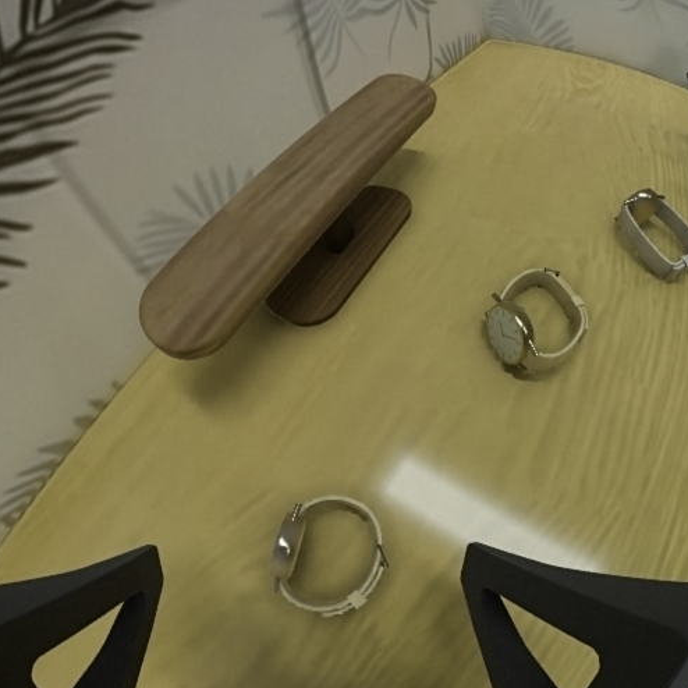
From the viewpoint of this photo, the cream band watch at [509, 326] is 7 in away.
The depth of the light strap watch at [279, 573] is 5 in.
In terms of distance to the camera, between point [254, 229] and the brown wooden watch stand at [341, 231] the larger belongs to the brown wooden watch stand at [341, 231].
